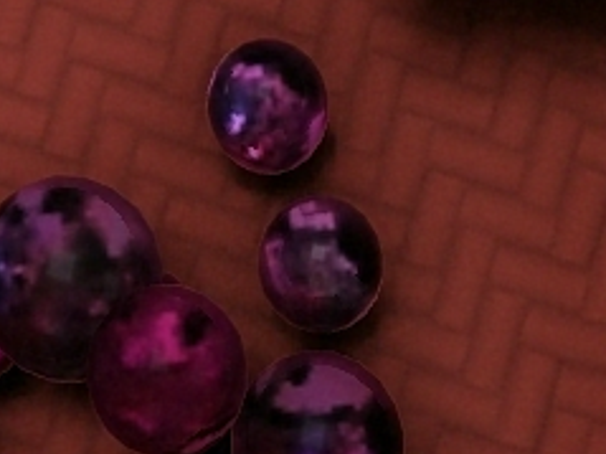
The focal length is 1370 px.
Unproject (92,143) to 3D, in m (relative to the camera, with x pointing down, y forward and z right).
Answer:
(-0.012, 0.206, -0.032)

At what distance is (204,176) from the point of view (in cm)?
20.5

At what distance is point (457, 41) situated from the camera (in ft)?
0.684

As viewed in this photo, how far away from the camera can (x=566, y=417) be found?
19.9 centimetres

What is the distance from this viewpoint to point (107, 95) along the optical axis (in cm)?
20.8

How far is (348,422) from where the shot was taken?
176mm

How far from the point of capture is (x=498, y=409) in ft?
0.653

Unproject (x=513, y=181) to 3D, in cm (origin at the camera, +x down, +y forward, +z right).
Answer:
(-0.7, 20.5, 3.1)

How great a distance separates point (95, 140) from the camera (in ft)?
0.677

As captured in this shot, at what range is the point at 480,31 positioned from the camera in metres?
0.209

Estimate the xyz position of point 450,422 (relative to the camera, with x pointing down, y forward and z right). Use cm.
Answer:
(2.9, 19.9, 2.1)

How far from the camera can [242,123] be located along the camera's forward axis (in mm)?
188
